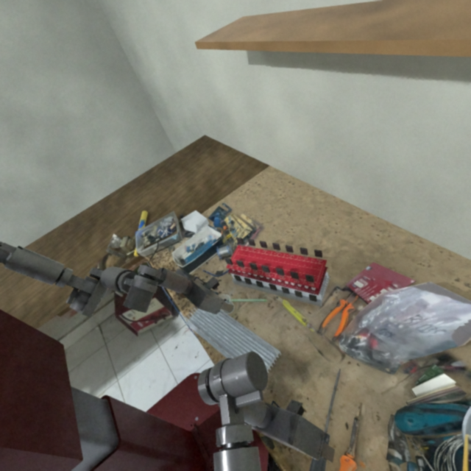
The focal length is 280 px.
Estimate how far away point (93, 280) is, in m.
0.771
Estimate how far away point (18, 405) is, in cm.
42.1
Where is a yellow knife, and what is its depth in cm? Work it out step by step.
Pixel: (291, 311)
Edge pixels: (276, 295), (314, 331)
Size in the image = √((314 − 276)² + (331 − 295)²) = 52 px
True size ≈ 15.7 cm
Depth = focal length × true size ÷ size in the image = 280 × 15.7 ÷ 52 = 84.5 cm
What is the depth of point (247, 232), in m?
1.112
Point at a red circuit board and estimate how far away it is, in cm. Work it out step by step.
Pixel: (286, 263)
Edge pixels: (235, 250), (323, 270)
Size in the image = √((323 − 235)² + (270 − 250)²) = 90 px
True size ≈ 29.5 cm
Depth = focal length × true size ÷ size in the image = 280 × 29.5 ÷ 90 = 91.8 cm
